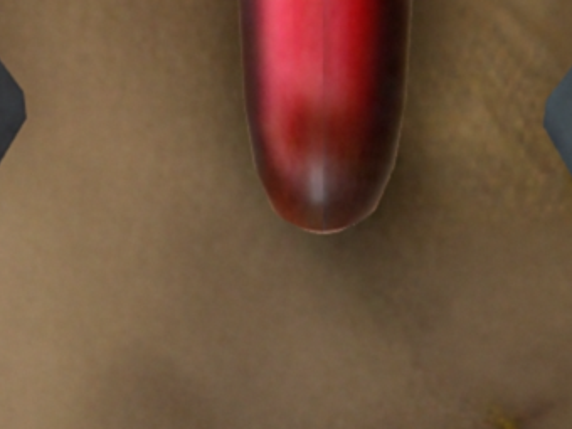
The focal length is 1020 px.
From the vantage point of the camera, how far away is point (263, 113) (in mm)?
119

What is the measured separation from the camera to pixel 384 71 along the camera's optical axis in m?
0.116

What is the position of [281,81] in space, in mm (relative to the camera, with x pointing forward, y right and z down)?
(115, 0, -15)

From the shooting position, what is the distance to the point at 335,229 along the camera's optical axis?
0.127 meters

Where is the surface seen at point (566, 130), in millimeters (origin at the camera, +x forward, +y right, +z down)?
(99, 27, -8)

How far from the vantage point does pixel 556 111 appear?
4.06 inches

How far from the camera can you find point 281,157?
0.120 metres

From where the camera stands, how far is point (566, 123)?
10.0cm

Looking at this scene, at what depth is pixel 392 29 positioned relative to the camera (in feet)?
0.378

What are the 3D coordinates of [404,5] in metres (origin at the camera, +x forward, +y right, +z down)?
(0.116, 0.014, -0.024)

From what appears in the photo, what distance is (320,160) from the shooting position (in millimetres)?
118

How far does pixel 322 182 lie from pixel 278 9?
0.021 meters

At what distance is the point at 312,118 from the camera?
0.116 m
